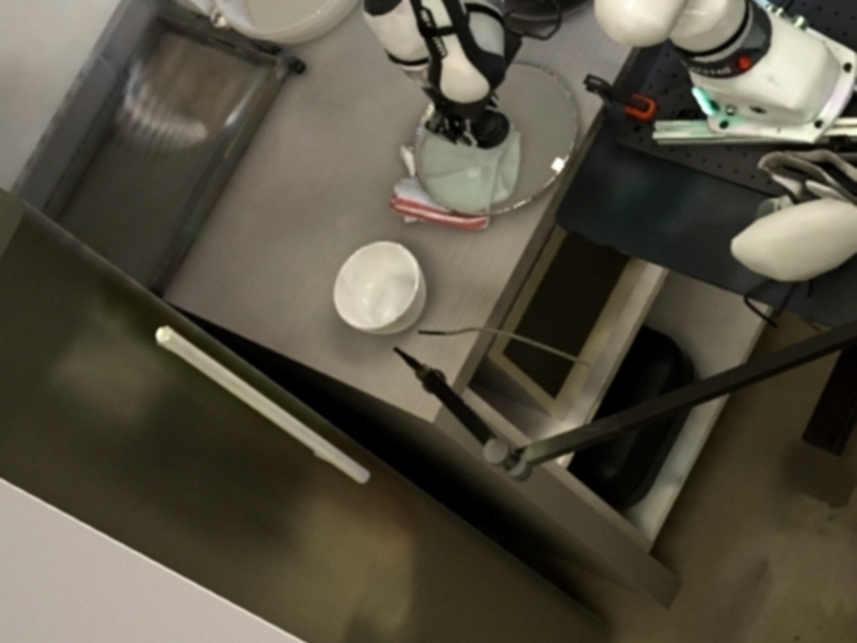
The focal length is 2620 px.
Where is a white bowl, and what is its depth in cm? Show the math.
Pixel: (386, 268)
Endpoints: (379, 241), (379, 333)
Apparent span = 333 - 241 = 92 px
Physical span ≈ 13.4 cm
Distance from the camera = focal length · physical span / apparent span = 2620 · 13.4 / 92 = 381.6 cm
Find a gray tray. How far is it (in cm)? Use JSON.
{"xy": [162, 190], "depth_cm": 396.2}
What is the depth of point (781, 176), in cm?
332.9
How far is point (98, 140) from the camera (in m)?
4.055
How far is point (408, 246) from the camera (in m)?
3.720
